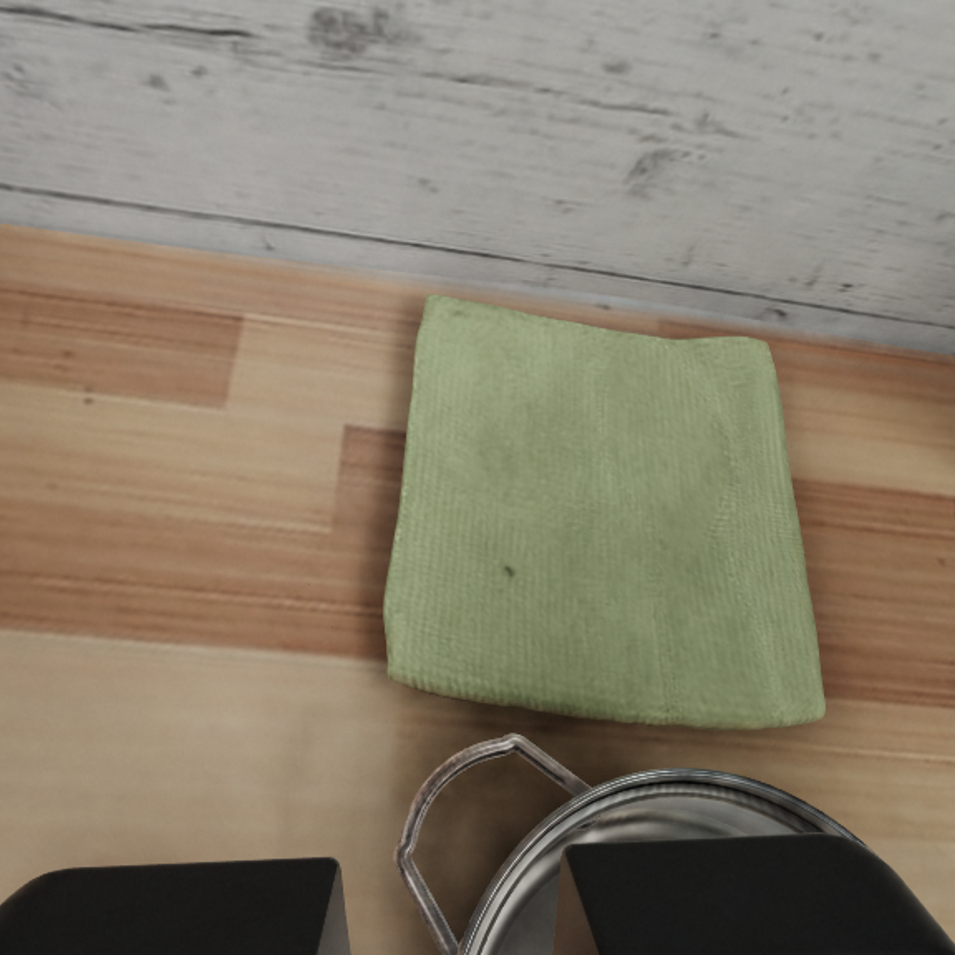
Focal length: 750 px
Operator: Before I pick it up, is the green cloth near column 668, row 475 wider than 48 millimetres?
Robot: Yes.
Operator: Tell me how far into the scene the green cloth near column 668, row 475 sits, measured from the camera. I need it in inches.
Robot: Roughly 7.8 inches.
